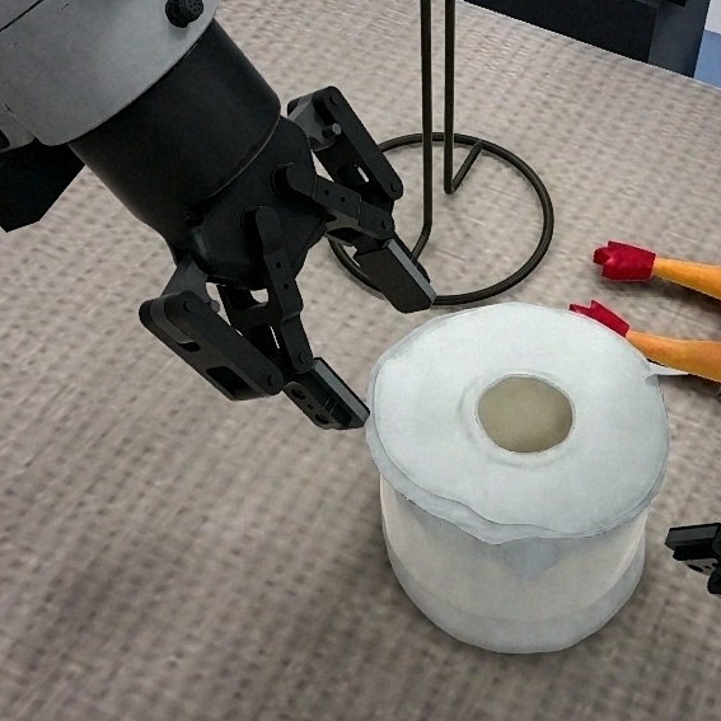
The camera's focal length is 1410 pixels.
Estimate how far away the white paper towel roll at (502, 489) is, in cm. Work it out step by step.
Real size: about 15.5 cm
Edge pixels: (469, 643), (543, 306)
Apparent size = sqrt((543 - 469)^2 + (643 - 306)^2) = 345 px
Distance = focal length * real size / apparent size = 1410 * 15.5 / 345 = 63.3 cm
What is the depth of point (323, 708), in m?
0.62
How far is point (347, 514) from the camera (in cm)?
67.8
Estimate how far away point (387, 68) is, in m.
0.86
